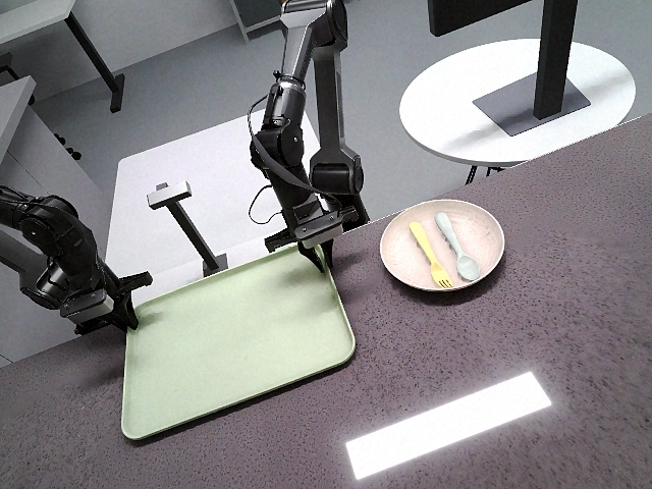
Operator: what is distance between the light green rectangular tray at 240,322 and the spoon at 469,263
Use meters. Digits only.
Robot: 0.389
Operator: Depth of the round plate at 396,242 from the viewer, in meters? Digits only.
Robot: 0.777
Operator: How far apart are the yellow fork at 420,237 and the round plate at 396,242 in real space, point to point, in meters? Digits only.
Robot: 0.042
